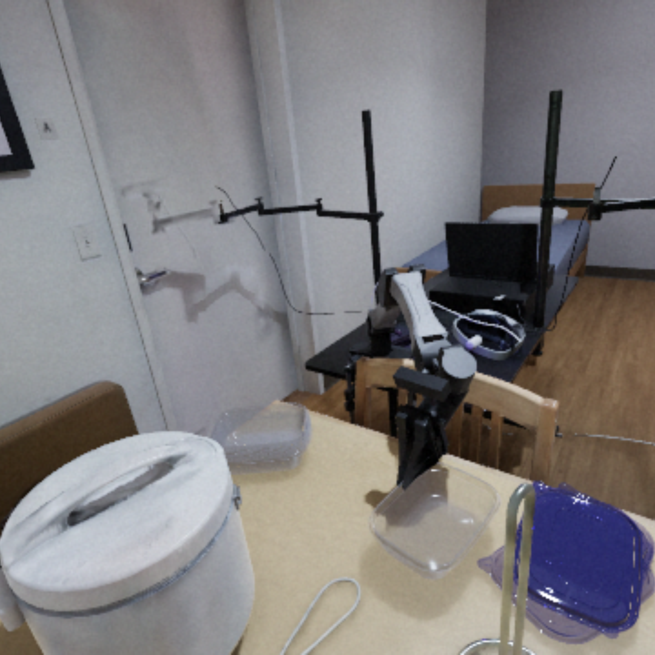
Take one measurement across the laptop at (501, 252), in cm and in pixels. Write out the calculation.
True span ≈ 32.9 cm
Edge pixels: (447, 251), (536, 253)
Span in pixels = √((536 - 447)² + (253 - 251)²) = 89 px
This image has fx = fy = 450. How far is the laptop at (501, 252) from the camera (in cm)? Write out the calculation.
Depth = focal length × true span / span in pixels = 450 × 32.9 / 89 = 166.3 cm
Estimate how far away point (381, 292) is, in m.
1.04
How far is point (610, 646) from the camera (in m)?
0.56
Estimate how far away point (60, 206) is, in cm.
138.5
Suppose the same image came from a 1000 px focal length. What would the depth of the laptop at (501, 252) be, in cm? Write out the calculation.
Depth = focal length × true span / span in pixels = 1000 × 32.9 / 89 = 369.7 cm
